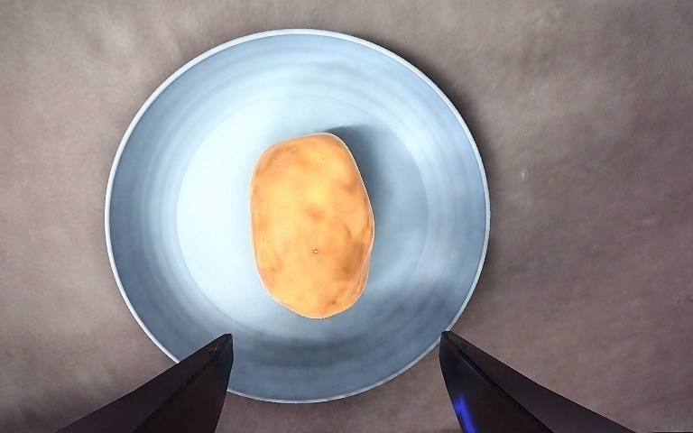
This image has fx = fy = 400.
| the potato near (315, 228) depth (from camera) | 17 cm |
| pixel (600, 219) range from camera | 26 cm |
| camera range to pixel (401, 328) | 24 cm |
